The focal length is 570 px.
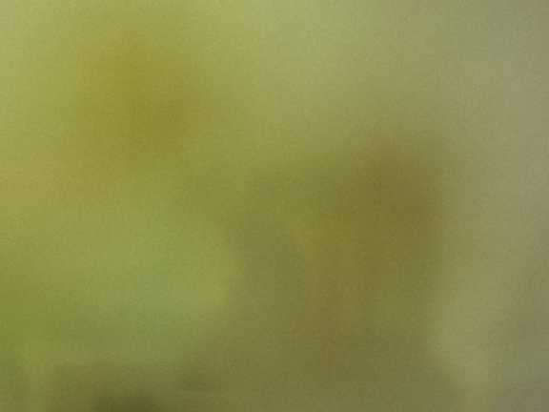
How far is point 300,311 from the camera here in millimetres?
250

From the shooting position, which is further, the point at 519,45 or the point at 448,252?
the point at 448,252

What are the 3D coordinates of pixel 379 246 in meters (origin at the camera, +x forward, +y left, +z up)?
(0.244, -0.046, -0.018)

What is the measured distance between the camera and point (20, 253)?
236 millimetres

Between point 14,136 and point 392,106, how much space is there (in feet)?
0.49

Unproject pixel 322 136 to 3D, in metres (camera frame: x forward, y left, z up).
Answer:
(0.231, -0.020, 0.028)

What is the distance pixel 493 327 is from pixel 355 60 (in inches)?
5.39

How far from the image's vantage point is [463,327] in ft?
0.84

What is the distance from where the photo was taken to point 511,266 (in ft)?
0.82

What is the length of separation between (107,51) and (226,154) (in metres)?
0.06

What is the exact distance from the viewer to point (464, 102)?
0.23 metres

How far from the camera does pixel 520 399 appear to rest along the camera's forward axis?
0.27 metres

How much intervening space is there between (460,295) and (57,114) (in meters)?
0.19

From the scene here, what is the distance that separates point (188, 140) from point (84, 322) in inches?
3.60

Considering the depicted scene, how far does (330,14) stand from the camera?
219mm

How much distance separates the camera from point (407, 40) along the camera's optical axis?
8.76 inches

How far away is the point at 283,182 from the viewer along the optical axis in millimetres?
235

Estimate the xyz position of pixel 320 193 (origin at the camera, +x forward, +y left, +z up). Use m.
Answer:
(0.237, -0.019, 0.005)

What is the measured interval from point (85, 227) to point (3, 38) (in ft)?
0.26
